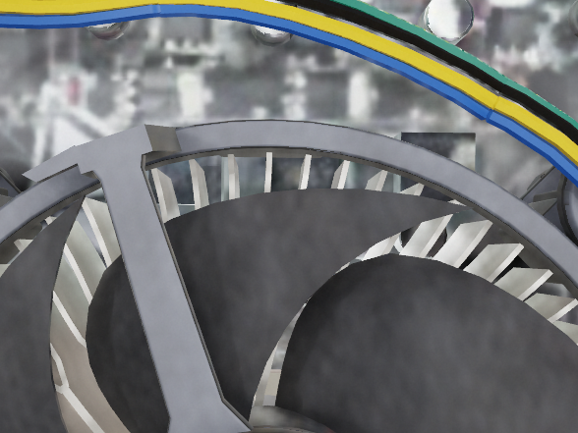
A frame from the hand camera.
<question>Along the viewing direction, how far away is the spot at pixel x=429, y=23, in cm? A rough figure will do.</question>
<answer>14</answer>
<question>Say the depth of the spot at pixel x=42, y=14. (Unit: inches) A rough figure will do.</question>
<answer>4</answer>
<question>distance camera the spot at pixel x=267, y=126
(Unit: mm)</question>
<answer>114</answer>
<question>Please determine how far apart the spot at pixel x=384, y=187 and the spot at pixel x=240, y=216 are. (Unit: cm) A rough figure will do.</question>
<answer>5</answer>
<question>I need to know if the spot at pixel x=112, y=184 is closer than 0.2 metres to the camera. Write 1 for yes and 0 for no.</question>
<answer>1</answer>
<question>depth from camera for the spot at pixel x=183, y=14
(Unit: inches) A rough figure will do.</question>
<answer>4</answer>
